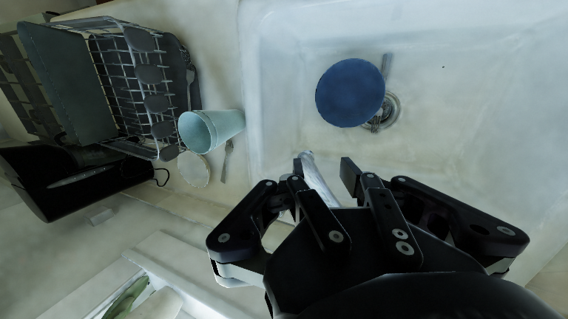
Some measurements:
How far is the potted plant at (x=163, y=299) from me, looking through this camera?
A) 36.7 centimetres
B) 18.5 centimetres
A)
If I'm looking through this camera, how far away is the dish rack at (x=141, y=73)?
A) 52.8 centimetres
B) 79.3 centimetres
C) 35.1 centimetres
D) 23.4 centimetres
C)
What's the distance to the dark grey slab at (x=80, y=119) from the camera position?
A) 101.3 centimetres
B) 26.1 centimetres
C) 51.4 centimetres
C)
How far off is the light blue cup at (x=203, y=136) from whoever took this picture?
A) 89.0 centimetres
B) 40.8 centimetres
B)
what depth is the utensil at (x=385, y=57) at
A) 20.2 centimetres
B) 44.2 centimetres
B)
